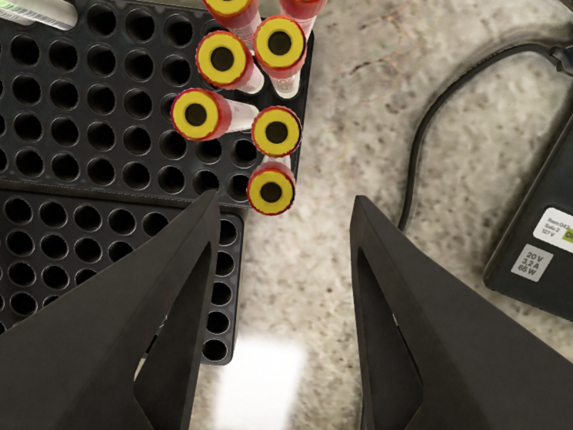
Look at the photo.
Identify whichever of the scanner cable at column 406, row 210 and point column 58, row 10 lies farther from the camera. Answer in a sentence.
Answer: Of the scanner cable at column 406, row 210 and point column 58, row 10, the camera is farther from the scanner cable at column 406, row 210.
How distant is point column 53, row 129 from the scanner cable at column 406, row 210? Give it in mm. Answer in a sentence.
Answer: In the real scene, the scanner cable at column 406, row 210 and point column 53, row 129 are separated by 194 mm, point to point.
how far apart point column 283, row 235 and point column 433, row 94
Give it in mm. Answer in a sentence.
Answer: The Euclidean distance from point column 283, row 235 to point column 433, row 94 measures 117 mm.
